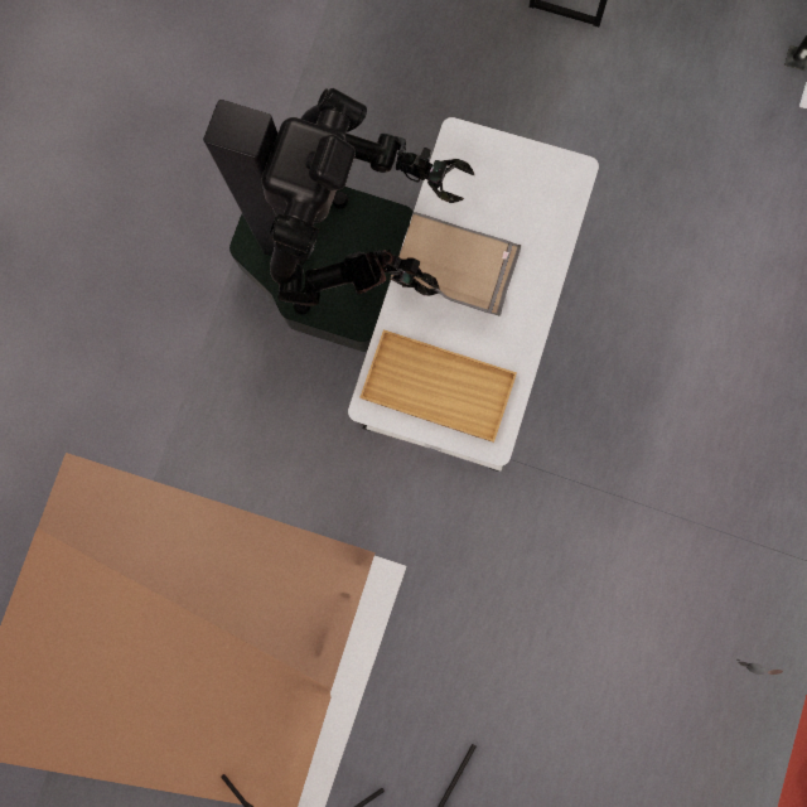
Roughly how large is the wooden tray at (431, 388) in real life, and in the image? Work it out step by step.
Real size ≈ 48.1 cm
Edges: (374, 364), (503, 407)
Size in the image = sqrt((503 - 374)^2 + (407 - 364)^2) = 136 px
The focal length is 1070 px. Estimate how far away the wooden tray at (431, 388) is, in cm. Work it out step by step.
Depth = focal length * real size / size in the image = 1070 * 48.1 / 136 = 378.4 cm
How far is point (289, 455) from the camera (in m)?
4.582
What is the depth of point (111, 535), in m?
4.536
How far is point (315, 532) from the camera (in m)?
4.524
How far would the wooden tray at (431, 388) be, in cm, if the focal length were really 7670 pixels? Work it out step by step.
Depth = focal length * real size / size in the image = 7670 * 48.1 / 136 = 2712.7 cm
